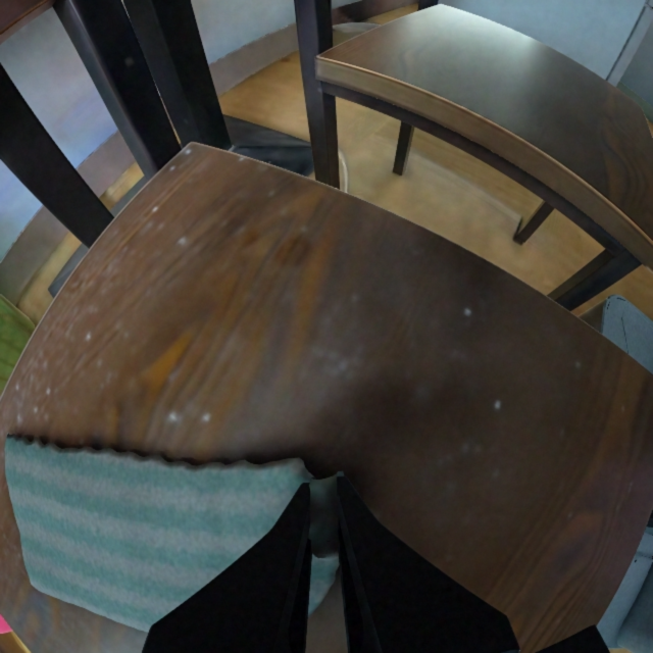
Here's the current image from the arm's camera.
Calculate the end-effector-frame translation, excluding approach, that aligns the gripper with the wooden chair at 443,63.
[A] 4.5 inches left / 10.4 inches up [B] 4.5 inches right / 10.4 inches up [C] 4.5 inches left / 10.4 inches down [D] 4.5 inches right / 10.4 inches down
B
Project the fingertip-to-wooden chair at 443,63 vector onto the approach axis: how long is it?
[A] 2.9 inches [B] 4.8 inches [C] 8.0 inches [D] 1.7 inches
C
